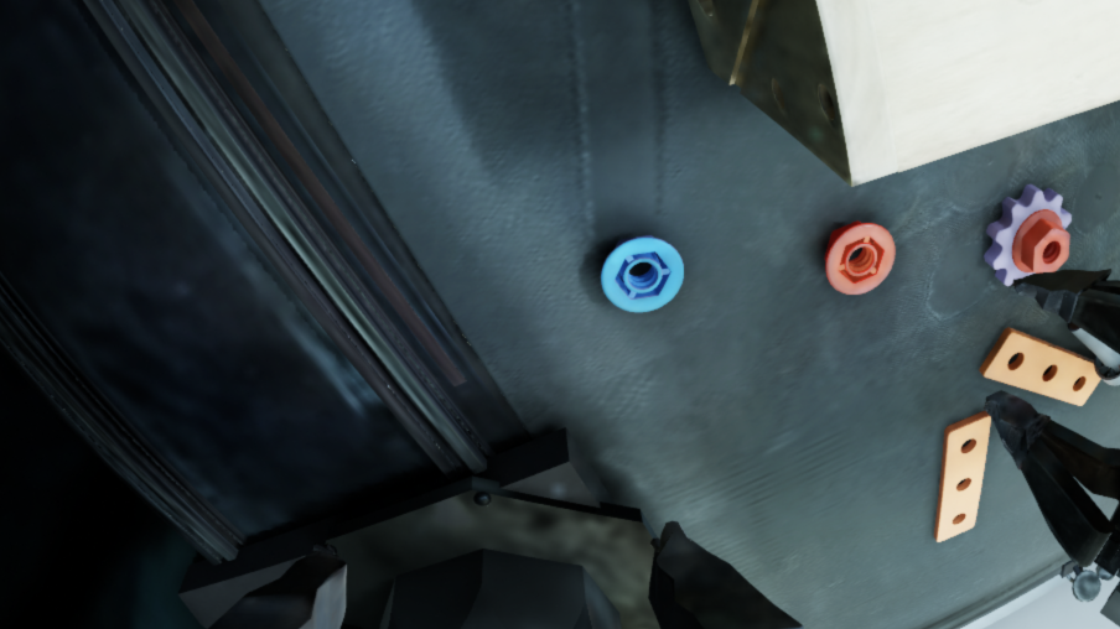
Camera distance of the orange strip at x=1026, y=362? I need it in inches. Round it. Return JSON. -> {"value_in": 12}
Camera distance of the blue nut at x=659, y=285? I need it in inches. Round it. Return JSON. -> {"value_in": 11}
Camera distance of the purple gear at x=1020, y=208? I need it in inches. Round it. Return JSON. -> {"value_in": 10}
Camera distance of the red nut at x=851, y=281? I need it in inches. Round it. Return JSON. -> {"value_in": 11}
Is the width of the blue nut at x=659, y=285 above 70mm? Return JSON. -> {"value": false}
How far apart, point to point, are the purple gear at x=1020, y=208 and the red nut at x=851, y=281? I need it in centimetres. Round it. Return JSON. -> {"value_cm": 10}
